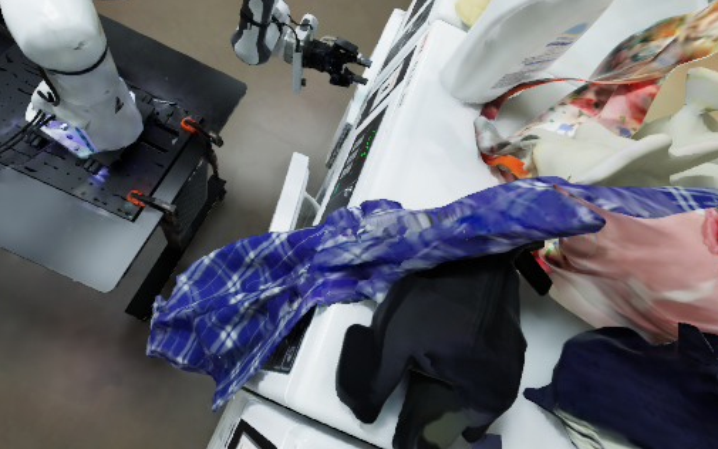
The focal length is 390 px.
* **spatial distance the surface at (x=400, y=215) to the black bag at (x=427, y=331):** 12 cm.
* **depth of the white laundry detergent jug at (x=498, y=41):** 56 cm.
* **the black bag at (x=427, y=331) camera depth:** 40 cm.
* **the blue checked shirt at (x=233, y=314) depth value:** 56 cm.
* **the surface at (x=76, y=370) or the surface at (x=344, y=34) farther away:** The surface at (x=344, y=34).
